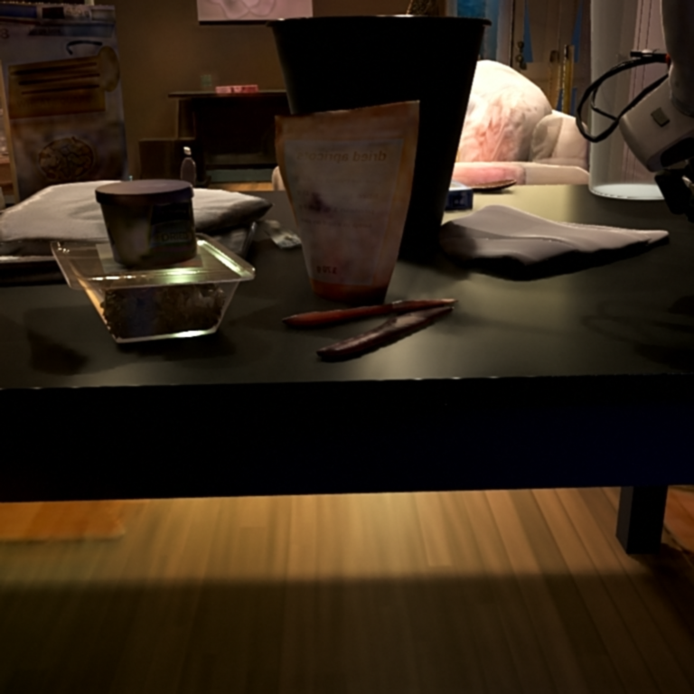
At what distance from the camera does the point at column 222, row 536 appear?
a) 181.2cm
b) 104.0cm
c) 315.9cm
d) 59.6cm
a) 181.2cm

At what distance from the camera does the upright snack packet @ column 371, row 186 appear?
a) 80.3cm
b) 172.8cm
a) 80.3cm

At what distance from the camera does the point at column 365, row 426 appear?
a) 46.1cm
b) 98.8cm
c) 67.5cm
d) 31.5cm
c) 67.5cm

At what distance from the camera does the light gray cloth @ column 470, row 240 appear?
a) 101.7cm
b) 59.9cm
a) 101.7cm

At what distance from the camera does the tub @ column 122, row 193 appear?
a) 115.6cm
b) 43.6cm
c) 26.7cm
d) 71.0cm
d) 71.0cm

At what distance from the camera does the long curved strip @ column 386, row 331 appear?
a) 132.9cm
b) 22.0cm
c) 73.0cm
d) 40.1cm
c) 73.0cm

